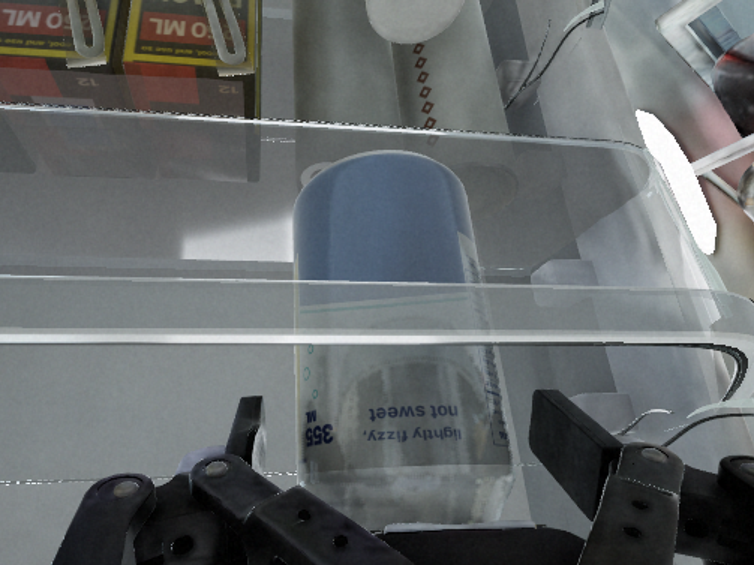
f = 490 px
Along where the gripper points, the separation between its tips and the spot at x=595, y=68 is 8.8cm.
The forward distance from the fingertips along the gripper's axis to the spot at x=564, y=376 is 6.2cm.
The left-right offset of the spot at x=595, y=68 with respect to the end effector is 10.8cm to the right.
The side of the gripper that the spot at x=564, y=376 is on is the right.
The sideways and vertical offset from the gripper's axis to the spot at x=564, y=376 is 9.7cm to the right and 1.8cm down.
